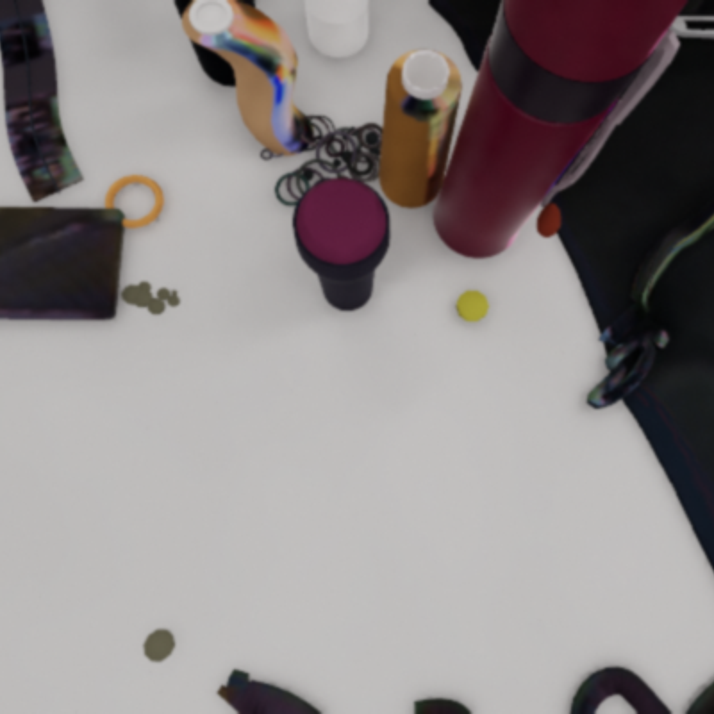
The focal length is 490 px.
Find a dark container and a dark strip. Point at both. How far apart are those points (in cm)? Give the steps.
Dark container: pixel (348, 225), depth ≈ 25.2 cm
Dark strip: pixel (41, 177), depth ≈ 37.2 cm
Difference across the image ≈ 25.4 cm
Depth difference = 37.2 - 25.2 = 12.0 cm
Distance = sqrt(difference across the image^2 + depth difference^2) = sqrt(25.4^2 + 12.0^2) = 28.1 cm
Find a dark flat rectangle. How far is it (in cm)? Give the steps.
Position in the image: (43, 247)
Edge pixels: (16, 207), (16, 319)
Size in pixels = 319 - 207 = 112 px
Actual size ≈ 8.6 cm
Distance = focal length * actual size / size in pixels = 490 * 8.6 / 112 = 37.6 cm
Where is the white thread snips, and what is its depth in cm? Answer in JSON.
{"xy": [679, 20], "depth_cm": 41.8}
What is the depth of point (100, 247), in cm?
35.8
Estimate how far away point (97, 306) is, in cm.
34.9
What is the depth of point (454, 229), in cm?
35.1
